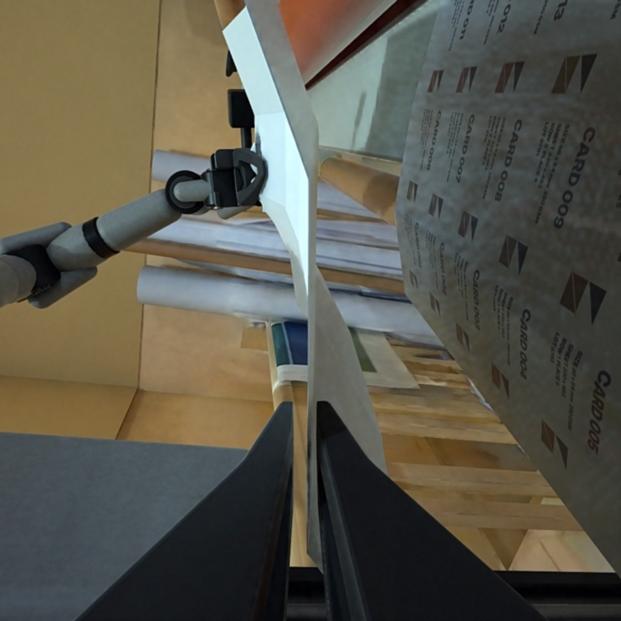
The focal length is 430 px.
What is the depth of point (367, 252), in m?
1.72
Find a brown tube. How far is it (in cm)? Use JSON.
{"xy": [228, 259], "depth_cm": 156.3}
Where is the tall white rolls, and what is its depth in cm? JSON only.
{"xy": [224, 294], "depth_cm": 166.8}
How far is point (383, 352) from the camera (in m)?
1.59
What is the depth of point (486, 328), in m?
0.28
